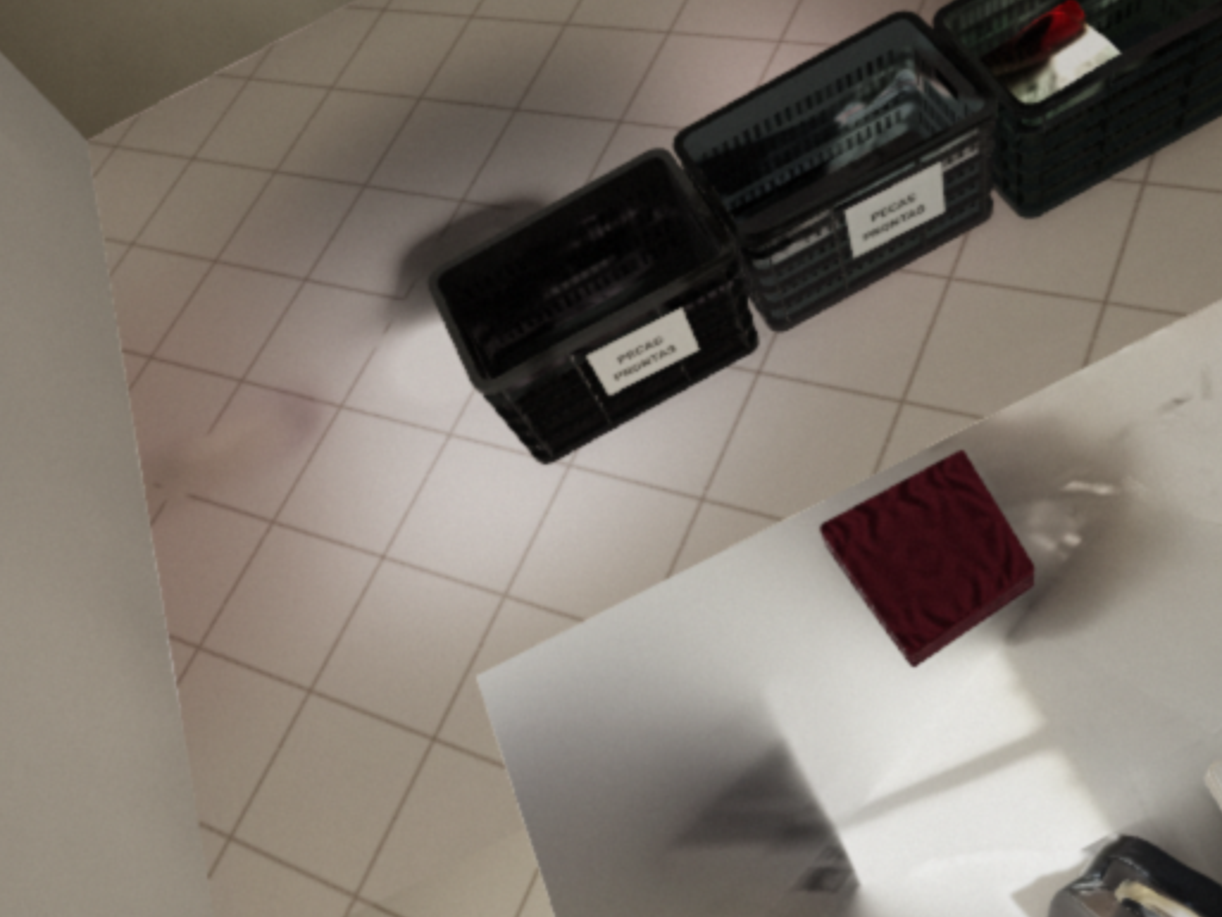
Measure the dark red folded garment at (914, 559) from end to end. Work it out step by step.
Real span ≈ 15.7 cm
Opposite edges: (862, 594), (995, 505)
Span in pixels = √((995 - 862)² + (594 - 505)²) = 160 px
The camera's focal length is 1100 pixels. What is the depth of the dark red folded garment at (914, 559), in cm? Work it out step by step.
Distance from the camera = focal length · real span / span in pixels = 1100 · 15.7 / 160 = 107.9 cm
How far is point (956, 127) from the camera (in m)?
2.028
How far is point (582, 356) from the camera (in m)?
2.082
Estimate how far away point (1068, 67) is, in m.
2.168
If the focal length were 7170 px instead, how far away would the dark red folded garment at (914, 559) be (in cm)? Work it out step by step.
Distance from the camera = focal length · real span / span in pixels = 7170 · 15.7 / 160 = 703.6 cm
